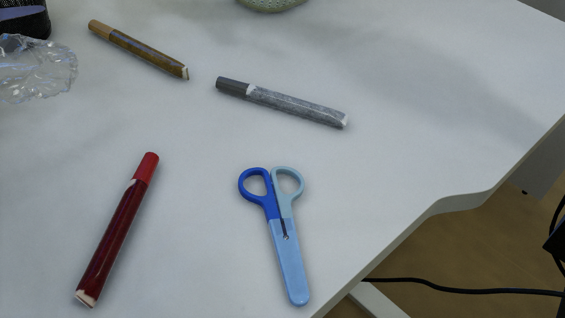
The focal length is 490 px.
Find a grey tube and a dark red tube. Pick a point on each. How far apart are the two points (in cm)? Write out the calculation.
Grey tube: pixel (313, 109), depth ~ 45.4 cm
Dark red tube: pixel (97, 281), depth ~ 30.5 cm
Offset across the image ~ 18.8 cm
Depth offset = 45.4 - 30.5 = 14.9 cm
Straight-line distance = sqrt(offset across the image**2 + depth offset**2) = sqrt(18.8**2 + 14.9**2) = 24.0 cm
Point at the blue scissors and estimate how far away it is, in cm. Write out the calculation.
Location: (270, 206)
Edge pixels: (237, 187), (290, 204)
Apparent span = sqrt((290 - 237)**2 + (204 - 187)**2) = 56 px
Actual span ~ 4.3 cm
Distance = focal length * actual span / apparent span = 490 * 4.3 / 56 = 37.6 cm
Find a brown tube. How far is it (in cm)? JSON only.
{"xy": [163, 64], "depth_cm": 47.8}
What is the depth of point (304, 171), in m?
0.414
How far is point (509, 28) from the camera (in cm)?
65.3
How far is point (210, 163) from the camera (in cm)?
40.6
